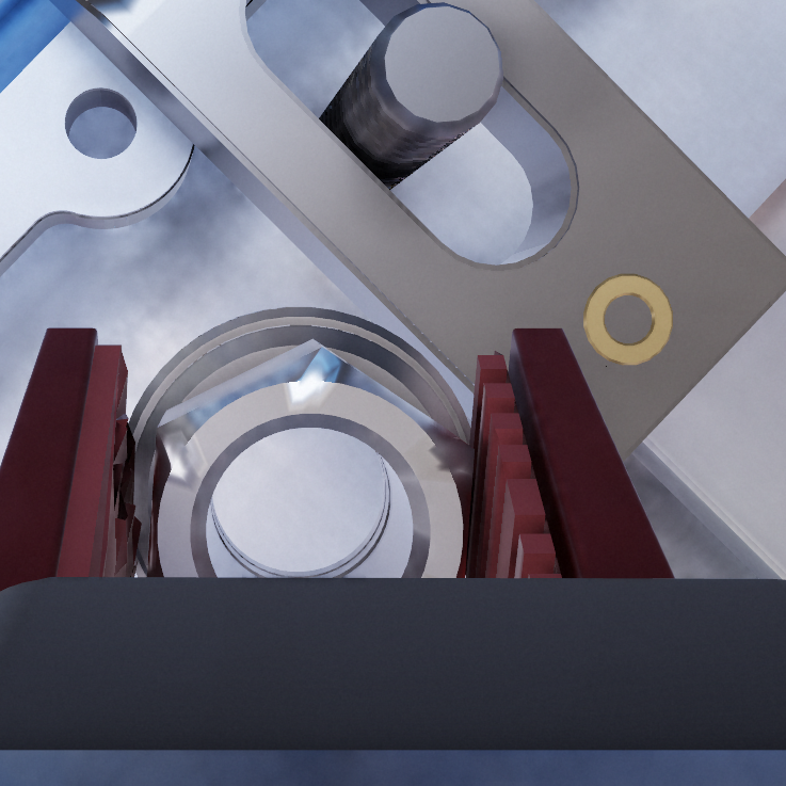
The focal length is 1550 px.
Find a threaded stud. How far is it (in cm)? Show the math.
Position in the image: (419, 86)
Opposite edges: (373, 42), (464, 134)
Span in pixels = √((464 − 373)² + (134 − 42)²) = 129 px
Actual span ≈ 1.4 cm
Depth = focal length × actual span ÷ span in pixels = 1550 × 1.4 ÷ 129 = 16.8 cm
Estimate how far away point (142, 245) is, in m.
0.250
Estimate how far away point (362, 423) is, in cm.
11.2
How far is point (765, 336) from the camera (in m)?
0.286
